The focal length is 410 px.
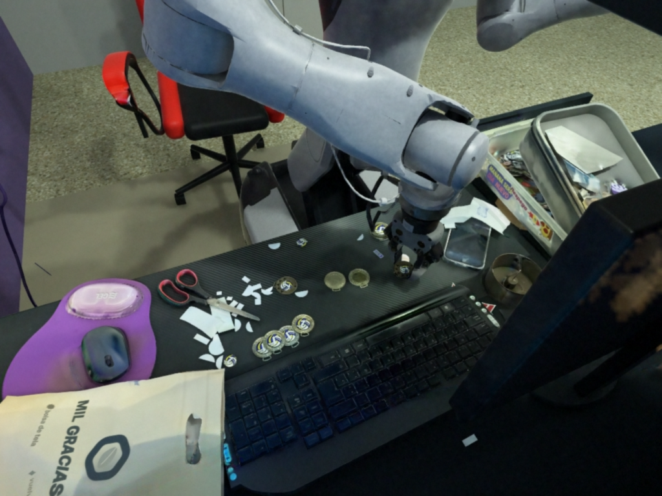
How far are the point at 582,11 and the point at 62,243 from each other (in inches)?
78.53

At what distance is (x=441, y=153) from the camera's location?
0.477 meters

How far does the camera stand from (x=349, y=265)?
73.2cm

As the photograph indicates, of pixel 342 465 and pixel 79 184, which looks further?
pixel 79 184

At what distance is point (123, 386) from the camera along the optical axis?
0.564 metres

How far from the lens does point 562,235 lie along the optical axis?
689mm

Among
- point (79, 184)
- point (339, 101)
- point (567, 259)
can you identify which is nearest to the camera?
point (567, 259)

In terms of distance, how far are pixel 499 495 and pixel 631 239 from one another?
0.446m

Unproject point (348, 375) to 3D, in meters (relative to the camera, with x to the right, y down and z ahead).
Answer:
(0.024, 0.182, 0.579)

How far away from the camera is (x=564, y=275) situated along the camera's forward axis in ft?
0.792

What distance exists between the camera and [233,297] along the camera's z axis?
2.241 feet

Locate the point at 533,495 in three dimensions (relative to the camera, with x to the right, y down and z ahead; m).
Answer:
(0.253, 0.310, 0.510)

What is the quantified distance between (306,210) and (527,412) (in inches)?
41.54

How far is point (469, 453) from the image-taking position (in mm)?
539

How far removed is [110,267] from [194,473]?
1.442m

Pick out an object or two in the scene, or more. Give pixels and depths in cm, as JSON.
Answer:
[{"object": "open container", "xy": [572, 206], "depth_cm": 68.6}, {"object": "white paper", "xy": [477, 208], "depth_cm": 79.8}, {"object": "monitor", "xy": [558, 361], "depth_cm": 37.5}]

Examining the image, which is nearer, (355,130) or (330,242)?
(355,130)

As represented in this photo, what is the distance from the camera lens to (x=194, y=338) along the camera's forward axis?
24.94 inches
